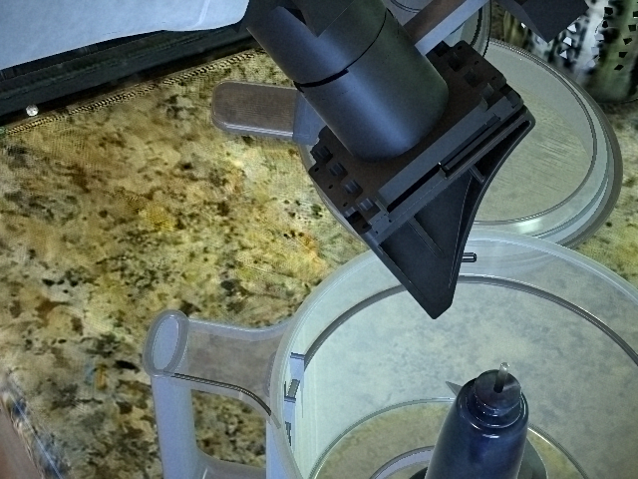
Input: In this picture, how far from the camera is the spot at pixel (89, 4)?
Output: roughly 702 mm
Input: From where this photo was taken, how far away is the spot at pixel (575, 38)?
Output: roughly 1224 mm
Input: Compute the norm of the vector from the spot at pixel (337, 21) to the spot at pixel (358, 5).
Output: roughly 13 mm
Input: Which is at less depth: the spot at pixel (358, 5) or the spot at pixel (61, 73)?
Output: the spot at pixel (358, 5)
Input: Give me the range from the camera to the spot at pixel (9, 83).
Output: roughly 1176 mm
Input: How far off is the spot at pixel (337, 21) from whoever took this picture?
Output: roughly 837 mm
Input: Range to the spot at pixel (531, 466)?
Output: roughly 980 mm
